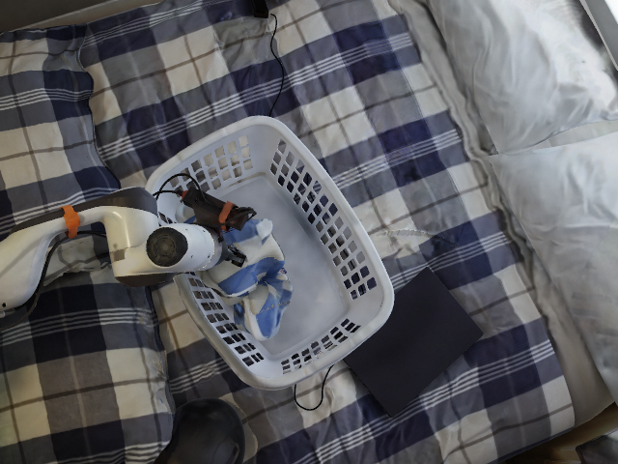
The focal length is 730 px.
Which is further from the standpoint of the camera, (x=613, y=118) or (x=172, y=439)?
(x=613, y=118)

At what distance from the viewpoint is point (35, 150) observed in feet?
5.539

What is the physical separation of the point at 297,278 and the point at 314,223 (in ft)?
0.499

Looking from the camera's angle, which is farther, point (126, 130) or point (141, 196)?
point (126, 130)

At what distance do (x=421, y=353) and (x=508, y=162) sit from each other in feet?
1.871

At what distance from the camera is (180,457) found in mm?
1649

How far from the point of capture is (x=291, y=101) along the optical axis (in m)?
2.002

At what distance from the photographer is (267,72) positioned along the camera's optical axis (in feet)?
6.597

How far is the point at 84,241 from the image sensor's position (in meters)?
1.668

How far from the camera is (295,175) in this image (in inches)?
76.90

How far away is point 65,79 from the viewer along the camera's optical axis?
1.815 meters

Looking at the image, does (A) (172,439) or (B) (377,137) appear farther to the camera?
(B) (377,137)

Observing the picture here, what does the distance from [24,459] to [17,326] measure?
0.293 meters

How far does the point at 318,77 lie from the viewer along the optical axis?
79.74 inches

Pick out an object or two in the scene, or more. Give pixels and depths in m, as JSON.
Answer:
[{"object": "laptop", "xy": [409, 338], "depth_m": 1.901}, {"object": "white laundry basket", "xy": [310, 261], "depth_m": 1.930}]

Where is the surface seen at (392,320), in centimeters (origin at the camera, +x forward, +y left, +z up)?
(191.3, -22.0, -23.2)

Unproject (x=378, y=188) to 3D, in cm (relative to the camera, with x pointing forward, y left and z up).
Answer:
(196.2, -18.6, 11.8)

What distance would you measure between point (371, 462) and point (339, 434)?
0.106 m
